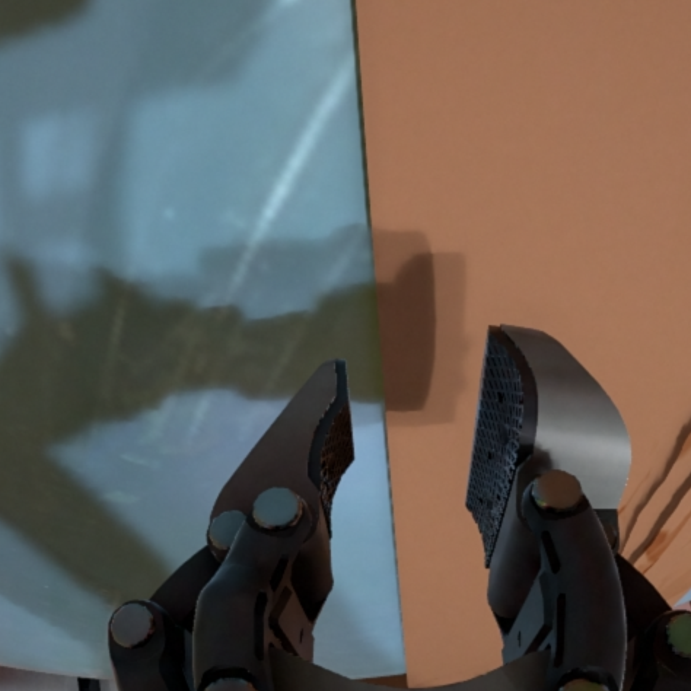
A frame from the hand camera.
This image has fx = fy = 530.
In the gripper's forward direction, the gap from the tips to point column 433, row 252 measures 1.5cm.
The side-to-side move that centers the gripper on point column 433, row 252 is 0.4cm right.
